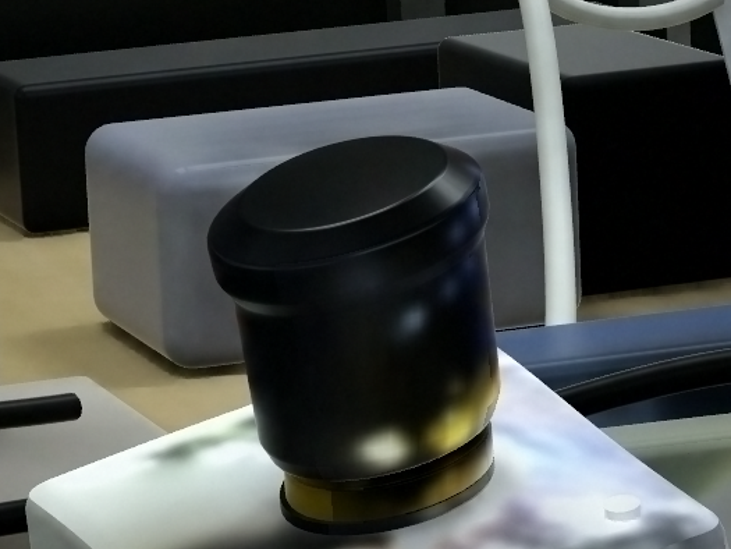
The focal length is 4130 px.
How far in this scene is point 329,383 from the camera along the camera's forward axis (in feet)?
1.781

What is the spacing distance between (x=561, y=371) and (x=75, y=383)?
0.154 metres

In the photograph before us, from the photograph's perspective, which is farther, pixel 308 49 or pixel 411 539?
pixel 308 49

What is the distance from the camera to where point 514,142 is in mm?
1092

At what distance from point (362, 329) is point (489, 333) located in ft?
0.074

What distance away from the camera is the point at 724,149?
1.145 m

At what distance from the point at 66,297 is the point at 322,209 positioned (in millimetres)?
645

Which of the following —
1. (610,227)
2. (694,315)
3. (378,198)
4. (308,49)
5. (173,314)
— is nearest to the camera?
(378,198)

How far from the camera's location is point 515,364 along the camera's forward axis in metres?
0.597

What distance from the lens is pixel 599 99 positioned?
3.705ft

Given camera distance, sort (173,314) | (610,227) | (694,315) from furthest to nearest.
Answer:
1. (610,227)
2. (173,314)
3. (694,315)

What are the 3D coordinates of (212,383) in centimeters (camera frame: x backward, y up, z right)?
(-106.2, -2.8, -3.9)

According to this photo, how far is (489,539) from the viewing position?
54.9 cm

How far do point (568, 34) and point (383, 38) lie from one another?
0.127 metres

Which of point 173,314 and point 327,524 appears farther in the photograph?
point 173,314

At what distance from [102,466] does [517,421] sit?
0.194 ft

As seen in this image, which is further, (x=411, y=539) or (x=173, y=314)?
(x=173, y=314)

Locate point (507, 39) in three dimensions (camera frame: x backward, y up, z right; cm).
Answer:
(-120.3, 6.8, 4.1)

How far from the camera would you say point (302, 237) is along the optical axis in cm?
53.6

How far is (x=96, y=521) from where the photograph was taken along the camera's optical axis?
0.571 meters

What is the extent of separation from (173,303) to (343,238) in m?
0.536

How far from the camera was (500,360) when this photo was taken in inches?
23.54

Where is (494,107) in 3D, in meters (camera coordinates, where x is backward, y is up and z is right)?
(-1.123, 0.045, 0.035)
